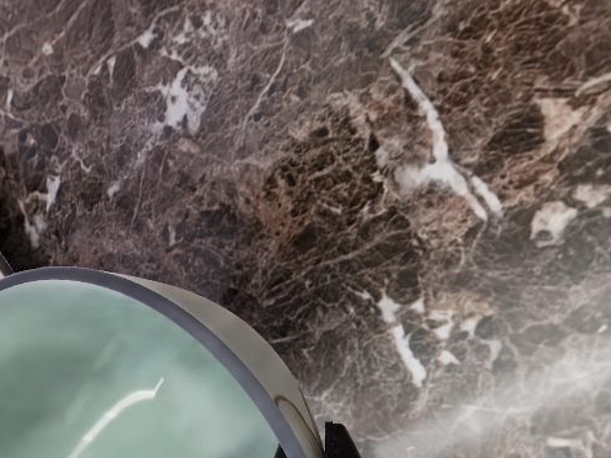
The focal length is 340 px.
> Give me the range from the camera to the point at (99, 231).
17.7 cm
> How much distance separates the camera from the point at (347, 75)?
13.5 cm
> What depth does the camera see the point at (69, 407) at?
11.8 cm
> Say how far the point at (99, 231) is from the point at (507, 353).
19.6 cm
> How far back from the lens is the point at (199, 391)?
12.9 cm
> Can you estimate how far the point at (69, 407) is from the point at (594, 95)?
21.0 cm
> From this vantage point, how far off is the point at (594, 95)?
11.3 cm
